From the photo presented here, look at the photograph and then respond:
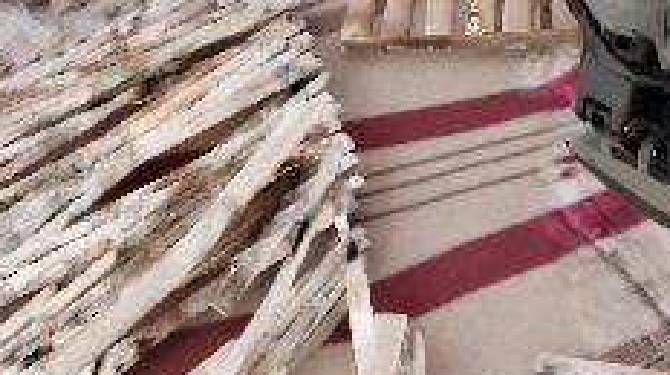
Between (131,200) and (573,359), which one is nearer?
(573,359)

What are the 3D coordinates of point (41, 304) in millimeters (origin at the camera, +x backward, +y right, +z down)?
(-873, -110, 44)

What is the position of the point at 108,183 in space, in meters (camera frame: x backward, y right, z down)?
(-0.904, -0.088, -0.002)

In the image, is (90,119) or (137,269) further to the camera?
(90,119)

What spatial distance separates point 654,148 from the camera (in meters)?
0.774

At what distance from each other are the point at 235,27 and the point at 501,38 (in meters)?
0.112

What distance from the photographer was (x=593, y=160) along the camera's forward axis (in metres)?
0.804

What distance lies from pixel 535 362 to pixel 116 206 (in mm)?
179

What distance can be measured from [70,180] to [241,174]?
7.1 centimetres

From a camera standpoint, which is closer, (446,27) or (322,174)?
(322,174)

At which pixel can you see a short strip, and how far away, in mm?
[570, 364], 829 mm

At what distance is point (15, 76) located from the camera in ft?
3.177

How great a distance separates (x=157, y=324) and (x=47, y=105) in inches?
4.93

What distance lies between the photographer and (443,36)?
3.202 ft

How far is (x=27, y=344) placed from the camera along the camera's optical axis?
862 mm

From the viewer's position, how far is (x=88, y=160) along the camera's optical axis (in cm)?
91.7

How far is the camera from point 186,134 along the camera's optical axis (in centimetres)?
92.2

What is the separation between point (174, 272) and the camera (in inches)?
33.18
